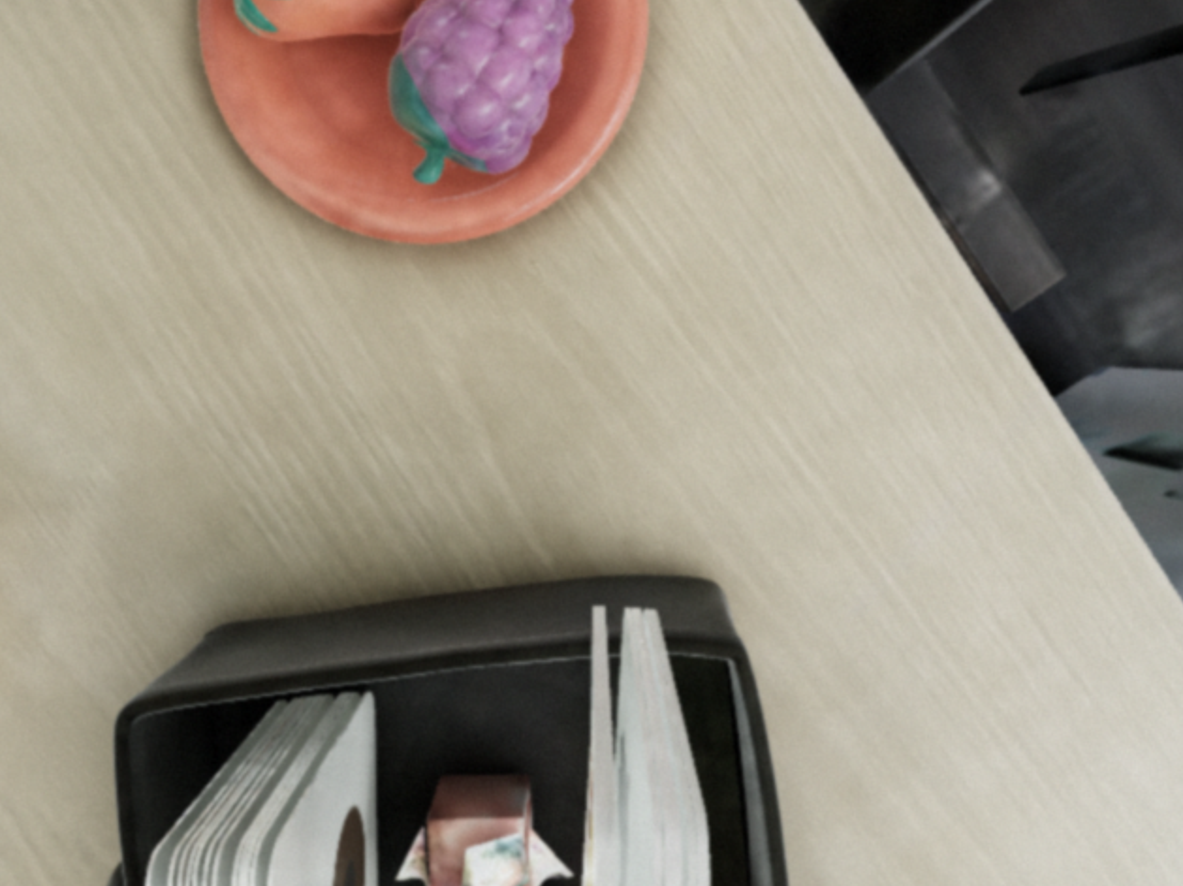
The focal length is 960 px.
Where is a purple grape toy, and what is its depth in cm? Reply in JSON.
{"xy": [488, 12], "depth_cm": 25.7}
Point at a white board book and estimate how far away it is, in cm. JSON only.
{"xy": [292, 819], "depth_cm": 21.7}
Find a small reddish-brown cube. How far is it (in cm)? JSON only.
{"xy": [465, 839], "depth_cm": 27.6}
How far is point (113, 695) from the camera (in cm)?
31.1
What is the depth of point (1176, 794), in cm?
31.3
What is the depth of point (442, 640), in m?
0.264
